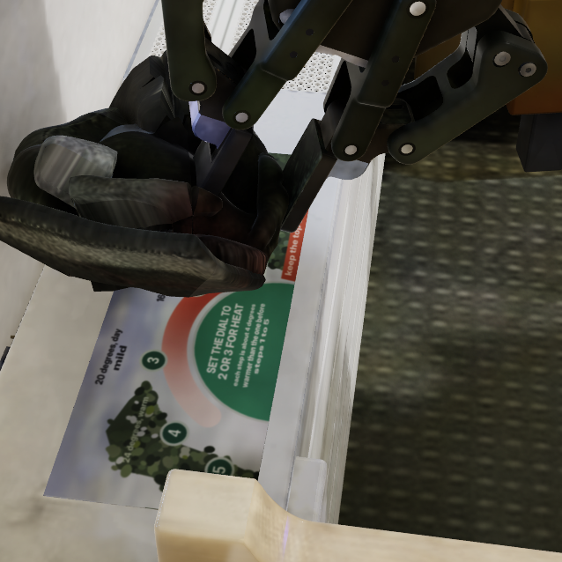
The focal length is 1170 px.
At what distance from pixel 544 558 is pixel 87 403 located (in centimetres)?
20.6

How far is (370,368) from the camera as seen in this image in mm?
1267

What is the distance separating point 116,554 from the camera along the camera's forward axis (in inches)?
16.14

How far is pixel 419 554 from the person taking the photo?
30.9cm

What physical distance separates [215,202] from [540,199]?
1117 millimetres

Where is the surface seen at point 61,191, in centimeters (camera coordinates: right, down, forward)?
(-7.4, -3.0, 39.4)

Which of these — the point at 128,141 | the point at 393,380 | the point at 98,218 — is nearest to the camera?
the point at 98,218

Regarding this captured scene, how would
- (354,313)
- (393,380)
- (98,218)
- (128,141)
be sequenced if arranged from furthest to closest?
(393,380) > (354,313) > (128,141) > (98,218)

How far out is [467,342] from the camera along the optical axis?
4.242ft

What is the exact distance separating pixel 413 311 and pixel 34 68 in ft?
2.944

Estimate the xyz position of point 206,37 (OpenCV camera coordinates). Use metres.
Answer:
(-0.024, -0.079, 0.377)

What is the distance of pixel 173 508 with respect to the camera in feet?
0.984

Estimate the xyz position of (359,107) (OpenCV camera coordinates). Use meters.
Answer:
(0.026, -0.056, 0.377)

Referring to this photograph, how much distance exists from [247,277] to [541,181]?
1.153 metres

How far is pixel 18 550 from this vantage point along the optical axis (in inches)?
16.20

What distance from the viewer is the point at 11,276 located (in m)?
0.473

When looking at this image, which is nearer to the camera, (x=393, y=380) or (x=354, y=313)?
(x=354, y=313)

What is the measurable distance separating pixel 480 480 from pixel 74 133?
0.807 m

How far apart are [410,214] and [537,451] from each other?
0.367m

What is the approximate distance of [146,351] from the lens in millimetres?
473

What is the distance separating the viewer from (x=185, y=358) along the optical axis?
18.54 inches

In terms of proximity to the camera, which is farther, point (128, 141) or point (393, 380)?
point (393, 380)
